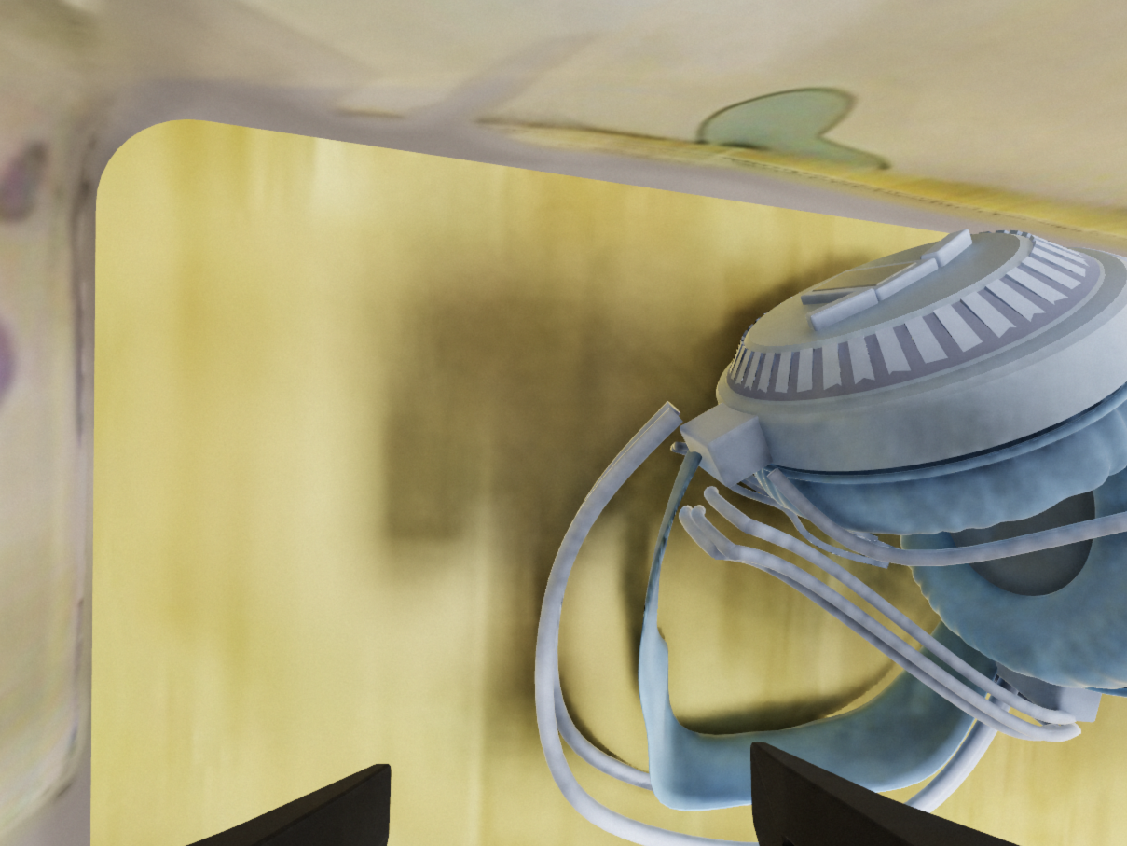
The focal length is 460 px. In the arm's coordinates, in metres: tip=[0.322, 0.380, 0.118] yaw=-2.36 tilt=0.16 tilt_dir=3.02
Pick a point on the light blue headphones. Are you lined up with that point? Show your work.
Light blue headphones: pixel (1089, 517)
Going straight down, the gripper lands at: (561, 598)
Offset right in the picture ≈ 0.141 m
Offset up in the picture ≈ 0.040 m
Picture right, in the arm's axes = (cos(yaw), sin(yaw)) = (cos(-2.36), sin(-2.36)) = (-0.710, -0.704)
Picture up, in the arm's axes = (-sin(yaw), cos(yaw)) = (0.704, -0.710)
Move = offset right × picture right + offset up × picture up = 0.141 × (-0.710, -0.704) + 0.040 × (0.704, -0.710) = (-0.072, -0.128) m
New position = tip + move = (0.322, 0.380) + (-0.072, -0.128) = (0.250, 0.252) m
Length of the move = √((-0.072)² + (-0.128)²) = 0.147 m
Lined up (within 0.02 m)? 0.147 ≥ 0.02, so no
